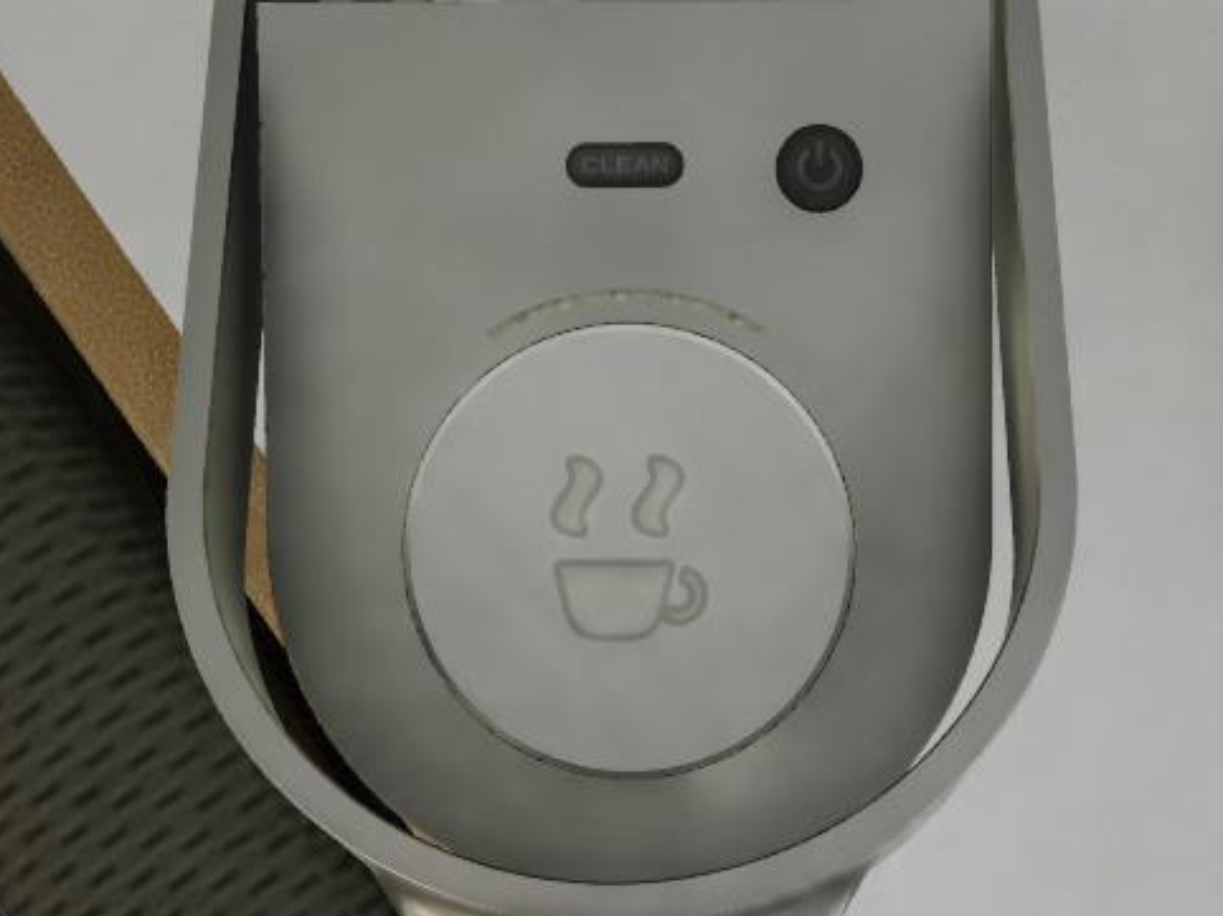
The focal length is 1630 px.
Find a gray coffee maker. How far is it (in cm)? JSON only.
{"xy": [574, 404], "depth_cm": 22.1}
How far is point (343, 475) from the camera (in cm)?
22.3
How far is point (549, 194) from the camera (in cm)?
22.1
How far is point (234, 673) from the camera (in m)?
0.194
